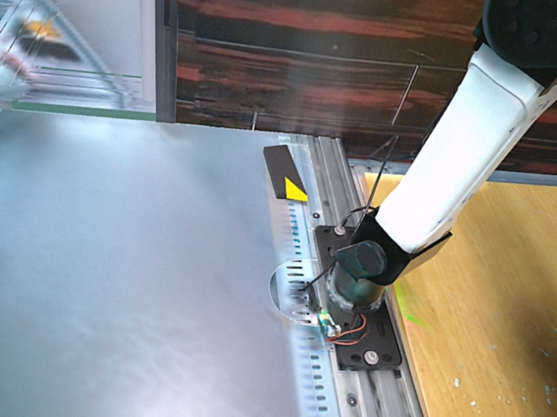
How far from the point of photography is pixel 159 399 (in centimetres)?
45.7

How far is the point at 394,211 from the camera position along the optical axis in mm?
443

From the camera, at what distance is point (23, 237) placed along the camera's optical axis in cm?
55.9

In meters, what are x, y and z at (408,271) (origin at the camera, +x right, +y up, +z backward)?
(0.128, -0.062, -0.474)

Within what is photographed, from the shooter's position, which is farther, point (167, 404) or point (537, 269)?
point (537, 269)

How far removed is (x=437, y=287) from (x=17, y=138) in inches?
23.89

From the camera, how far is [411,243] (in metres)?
0.437

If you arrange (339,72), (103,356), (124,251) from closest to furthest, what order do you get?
(103,356) < (124,251) < (339,72)

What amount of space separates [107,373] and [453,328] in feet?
1.297

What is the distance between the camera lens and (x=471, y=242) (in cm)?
69.6

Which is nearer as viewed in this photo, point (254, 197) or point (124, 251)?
point (124, 251)

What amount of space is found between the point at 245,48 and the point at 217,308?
367 mm

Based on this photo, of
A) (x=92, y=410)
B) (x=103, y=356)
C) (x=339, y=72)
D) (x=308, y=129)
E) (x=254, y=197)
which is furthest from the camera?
(x=308, y=129)

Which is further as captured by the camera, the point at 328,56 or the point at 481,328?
the point at 328,56

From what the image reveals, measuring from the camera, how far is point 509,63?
29.9 cm

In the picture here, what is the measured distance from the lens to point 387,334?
0.542 metres

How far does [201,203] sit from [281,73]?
231mm

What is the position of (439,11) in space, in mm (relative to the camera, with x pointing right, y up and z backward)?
(222, 272, -664)

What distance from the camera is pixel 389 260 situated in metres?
0.463

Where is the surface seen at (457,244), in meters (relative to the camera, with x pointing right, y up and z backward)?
(0.256, -0.051, -0.689)

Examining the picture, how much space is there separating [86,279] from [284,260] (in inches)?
9.10

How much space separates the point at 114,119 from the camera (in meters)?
0.740

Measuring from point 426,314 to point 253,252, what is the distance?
225mm
